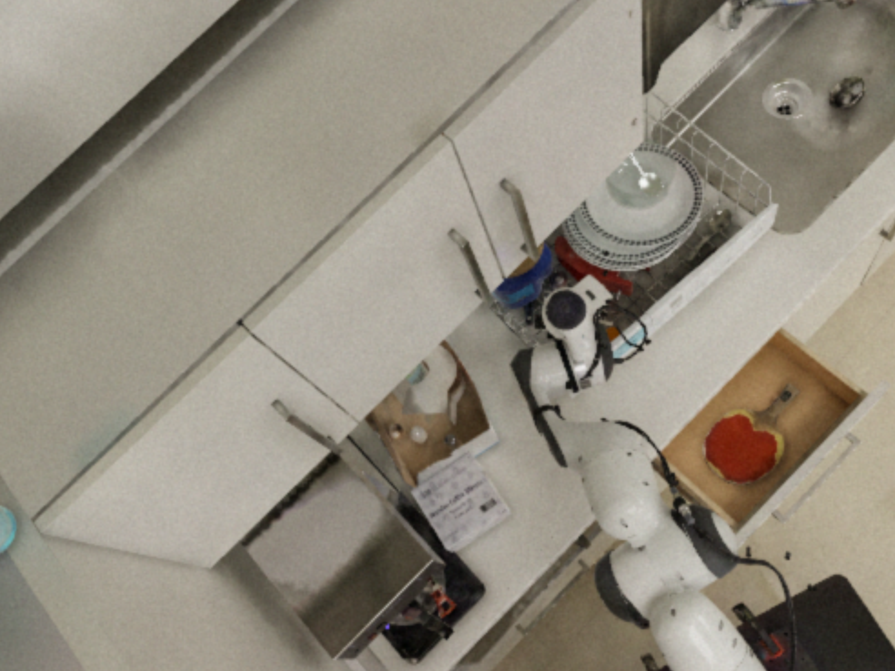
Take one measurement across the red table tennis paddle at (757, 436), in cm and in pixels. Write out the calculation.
Physical span ≈ 14.1 cm
Endpoints: (744, 409), (773, 469)
Apparent span = √((773 − 744)² + (469 − 409)²) = 67 px
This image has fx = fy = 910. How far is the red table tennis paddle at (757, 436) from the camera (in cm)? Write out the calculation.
Distance = focal length × physical span / apparent span = 910 × 14.1 / 67 = 191.5 cm
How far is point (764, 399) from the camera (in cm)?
200.1
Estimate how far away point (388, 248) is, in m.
1.20
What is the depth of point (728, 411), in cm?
200.1
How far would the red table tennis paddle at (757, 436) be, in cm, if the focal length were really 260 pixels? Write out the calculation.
Distance = focal length × physical span / apparent span = 260 × 14.1 / 67 = 54.7 cm
